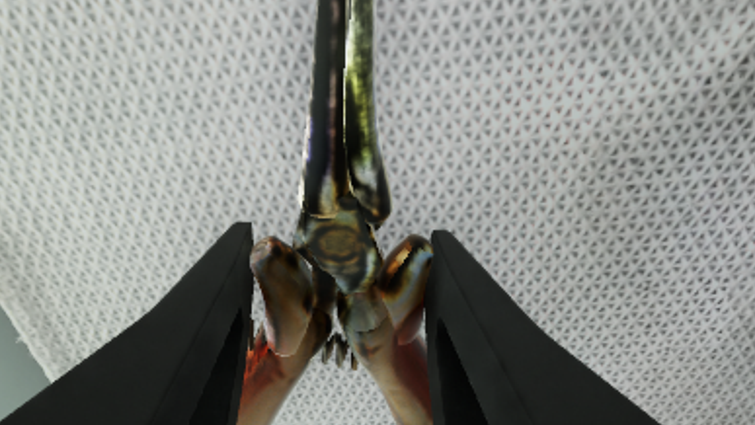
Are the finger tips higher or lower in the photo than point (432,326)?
Higher.
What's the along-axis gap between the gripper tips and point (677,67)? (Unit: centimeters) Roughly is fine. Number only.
3
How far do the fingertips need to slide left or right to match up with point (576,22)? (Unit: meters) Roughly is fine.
right by 0.04
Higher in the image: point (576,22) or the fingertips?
Point (576,22).
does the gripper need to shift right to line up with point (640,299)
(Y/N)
Y.
